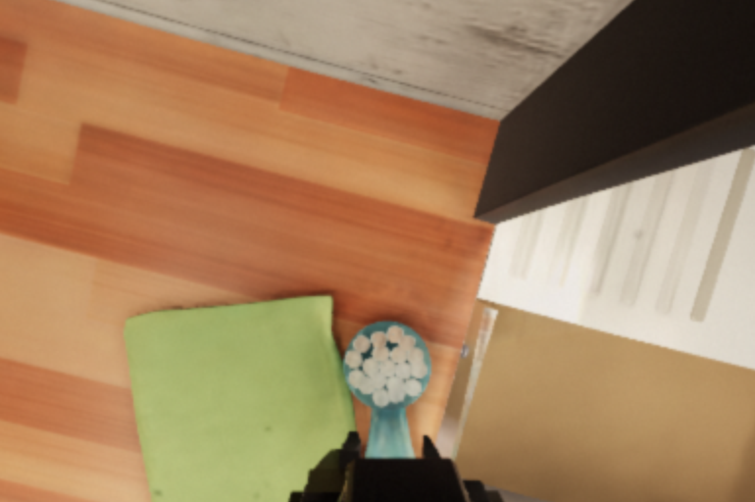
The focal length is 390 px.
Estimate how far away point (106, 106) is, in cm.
17.9
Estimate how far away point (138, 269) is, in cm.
18.4
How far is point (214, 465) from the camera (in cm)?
18.6
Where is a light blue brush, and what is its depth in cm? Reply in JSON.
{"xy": [383, 350], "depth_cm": 16.5}
